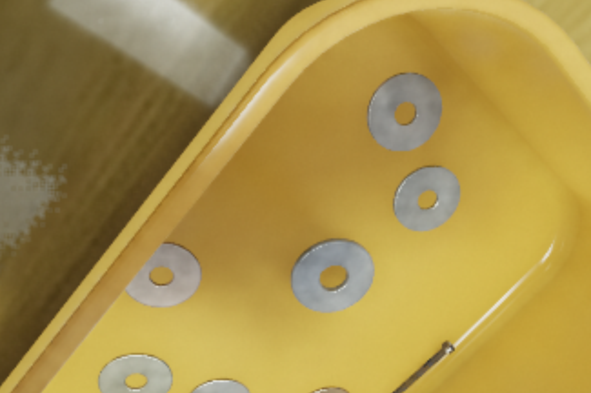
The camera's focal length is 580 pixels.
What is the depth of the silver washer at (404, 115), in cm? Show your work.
Physical size ≈ 2.4 cm
Edge pixels: (404, 72), (404, 151)
Apparent size = 151 - 72 = 79 px
Depth = focal length · physical size / apparent size = 580 · 2.4 / 79 = 17.6 cm
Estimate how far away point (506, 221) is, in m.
0.22
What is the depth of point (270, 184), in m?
0.18
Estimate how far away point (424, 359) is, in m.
0.25
